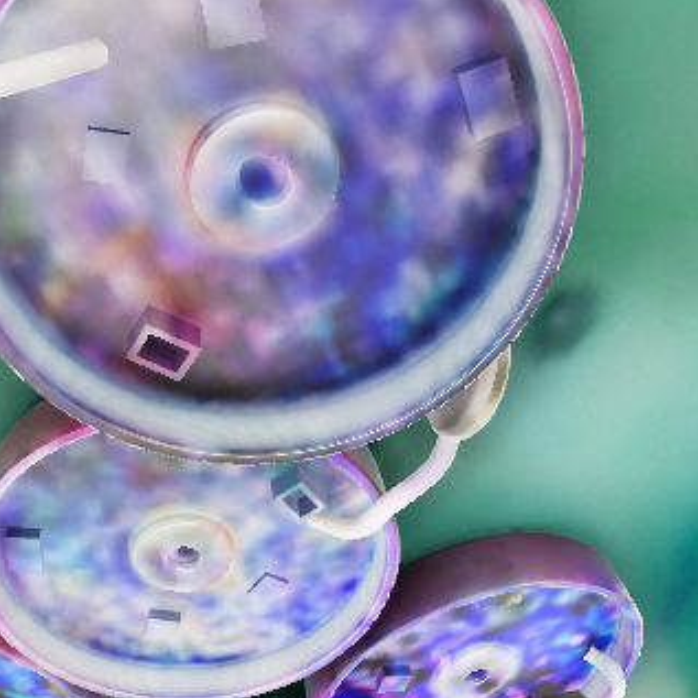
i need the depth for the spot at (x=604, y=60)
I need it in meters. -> Relative to the camera, the spot at (x=604, y=60) sits at a depth of 0.100 m.
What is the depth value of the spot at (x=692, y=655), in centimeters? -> The spot at (x=692, y=655) lies at roughly 17.4 cm from the camera.
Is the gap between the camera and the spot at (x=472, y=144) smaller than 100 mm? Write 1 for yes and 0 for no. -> 1
